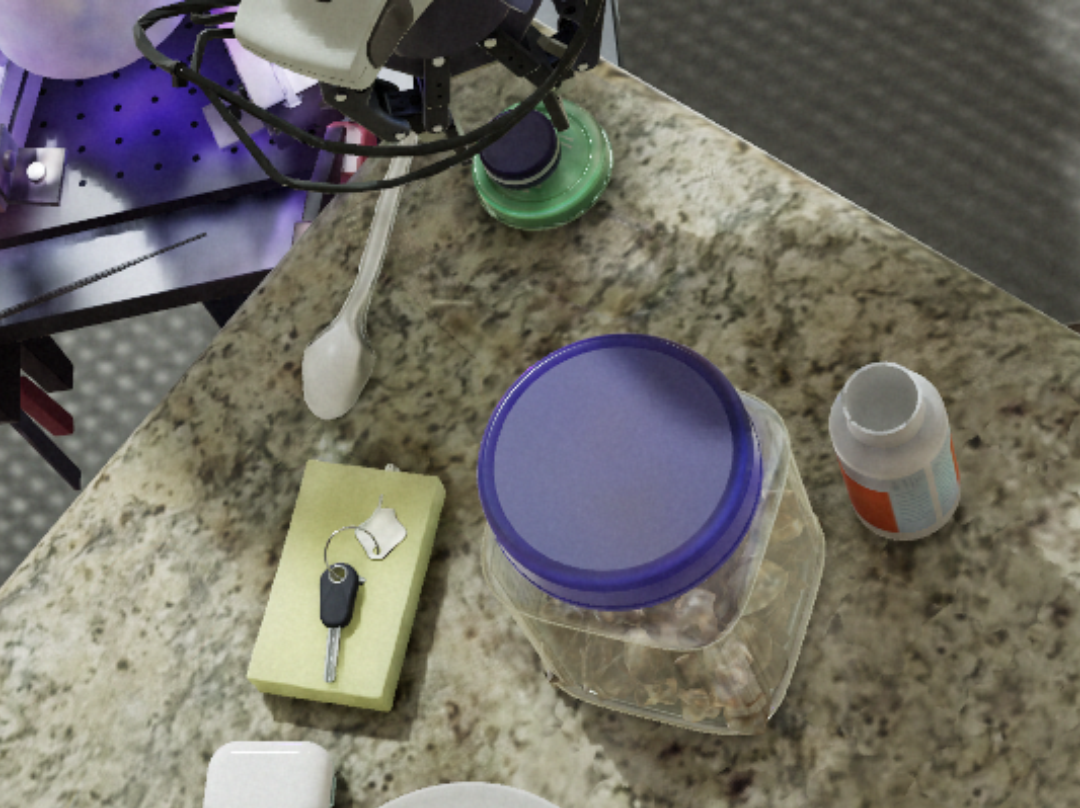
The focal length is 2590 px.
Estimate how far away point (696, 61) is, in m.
2.47
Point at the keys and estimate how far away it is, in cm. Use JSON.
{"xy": [367, 533], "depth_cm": 122.2}
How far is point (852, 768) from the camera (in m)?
1.14
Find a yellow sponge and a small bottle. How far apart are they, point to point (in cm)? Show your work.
Yellow sponge: at (371, 657), depth ≈ 120.2 cm
Small bottle: at (910, 466), depth ≈ 111.0 cm
Difference across the image ≈ 25.2 cm
Depth difference = 120.2 - 111.0 = 9.2 cm
Straight-line distance = sqrt(difference across the image^2 + depth difference^2) = sqrt(25.2^2 + 9.2^2) = 26.8 cm
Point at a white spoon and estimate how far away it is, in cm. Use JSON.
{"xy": [339, 353], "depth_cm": 127.9}
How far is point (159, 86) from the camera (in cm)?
166.5
